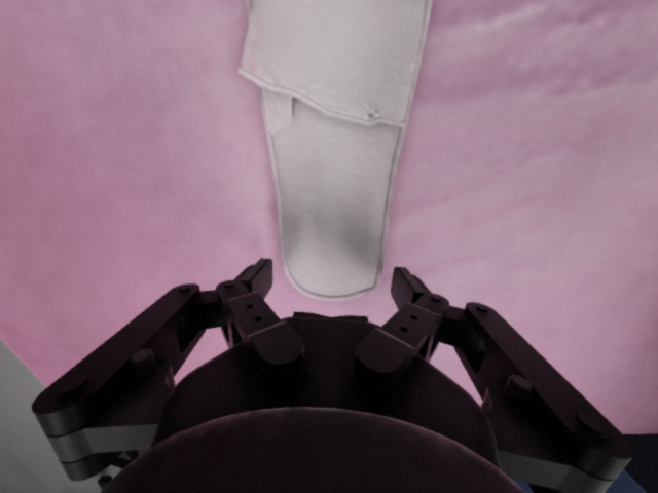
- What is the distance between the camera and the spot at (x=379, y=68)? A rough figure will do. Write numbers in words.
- twelve centimetres
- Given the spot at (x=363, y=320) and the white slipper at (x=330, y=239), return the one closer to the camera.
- the spot at (x=363, y=320)
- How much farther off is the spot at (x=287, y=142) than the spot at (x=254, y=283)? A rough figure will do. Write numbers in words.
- three centimetres
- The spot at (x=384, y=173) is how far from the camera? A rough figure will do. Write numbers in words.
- fifteen centimetres
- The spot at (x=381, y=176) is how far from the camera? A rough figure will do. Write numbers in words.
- fifteen centimetres
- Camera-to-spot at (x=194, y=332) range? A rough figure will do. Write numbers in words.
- ten centimetres
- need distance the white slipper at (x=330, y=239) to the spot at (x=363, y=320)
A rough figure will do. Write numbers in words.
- eight centimetres
